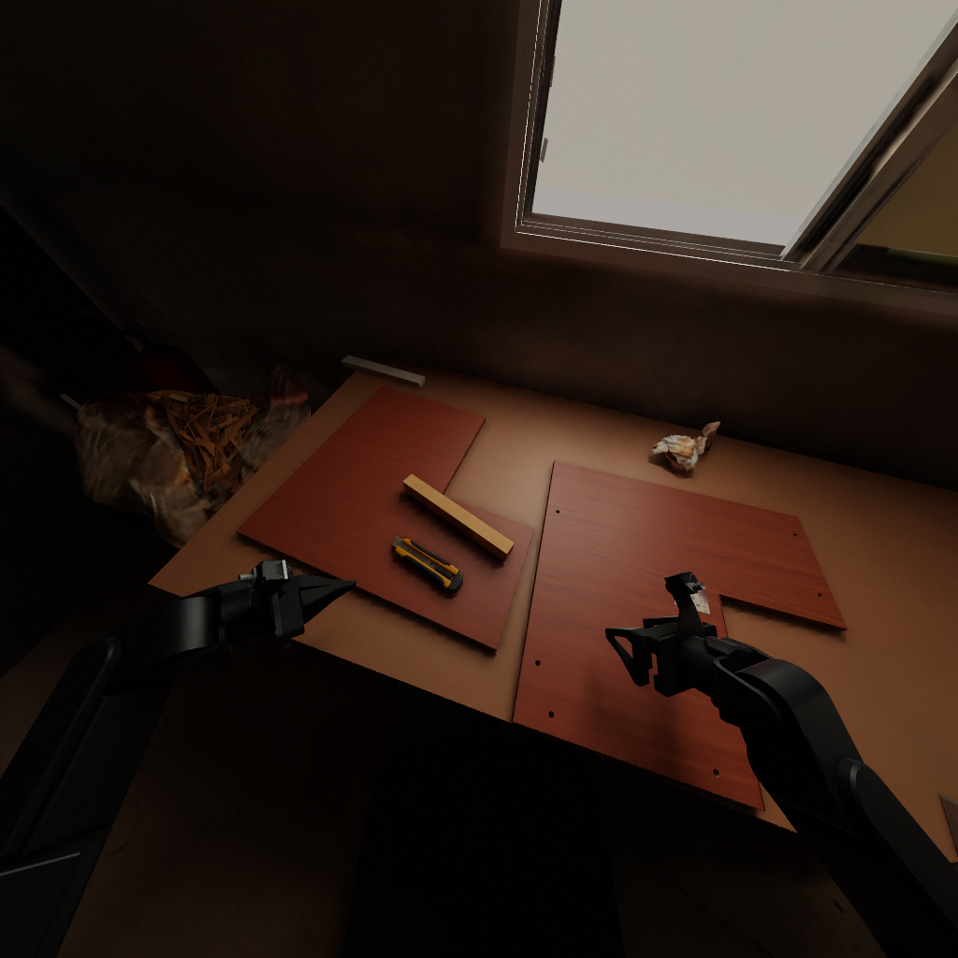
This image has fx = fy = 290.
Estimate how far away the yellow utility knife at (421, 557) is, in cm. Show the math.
Physical size ≈ 15.7 cm
Endpoints: (394, 539), (461, 585)
Apparent size = √((461 − 394)² + (585 − 539)²) = 81 px
Depth = focal length × physical size ÷ apparent size = 290 × 15.7 ÷ 81 = 56.2 cm
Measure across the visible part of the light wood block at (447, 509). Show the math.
Physical size ≈ 26.4 cm
Endpoints: (404, 479), (510, 553)
Apparent size = √((510 − 404)² + (553 − 479)²) = 129 px
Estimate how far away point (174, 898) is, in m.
0.79
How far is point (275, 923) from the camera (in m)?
0.77
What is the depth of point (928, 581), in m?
0.59
